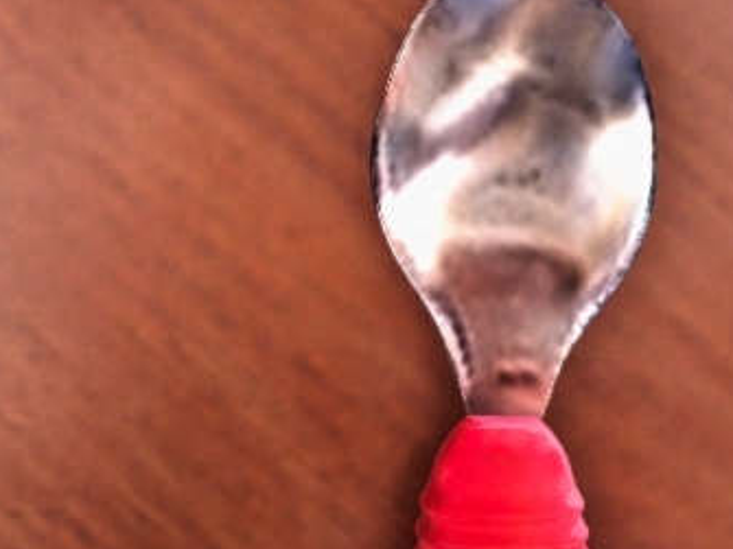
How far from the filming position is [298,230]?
131 millimetres

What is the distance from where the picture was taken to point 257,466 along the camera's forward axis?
0.438ft

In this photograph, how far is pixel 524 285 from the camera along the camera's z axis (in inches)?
4.91

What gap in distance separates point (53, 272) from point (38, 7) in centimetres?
3.2

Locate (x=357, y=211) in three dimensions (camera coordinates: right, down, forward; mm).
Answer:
(-1, -8, 130)

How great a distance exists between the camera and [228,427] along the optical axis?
0.13 meters

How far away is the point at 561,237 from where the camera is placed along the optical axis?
125 mm

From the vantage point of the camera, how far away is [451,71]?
0.404 feet

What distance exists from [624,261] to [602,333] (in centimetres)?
1.1

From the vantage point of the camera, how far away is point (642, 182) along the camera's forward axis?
12.2 centimetres

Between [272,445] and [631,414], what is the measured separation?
0.145 feet

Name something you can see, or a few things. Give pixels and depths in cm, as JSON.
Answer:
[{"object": "spoon", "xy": [478, 202], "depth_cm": 12.7}]

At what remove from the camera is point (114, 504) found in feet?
0.44

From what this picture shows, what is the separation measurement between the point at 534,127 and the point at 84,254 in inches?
2.24

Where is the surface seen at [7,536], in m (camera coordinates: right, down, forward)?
(-0.044, 0.033, 0.137)
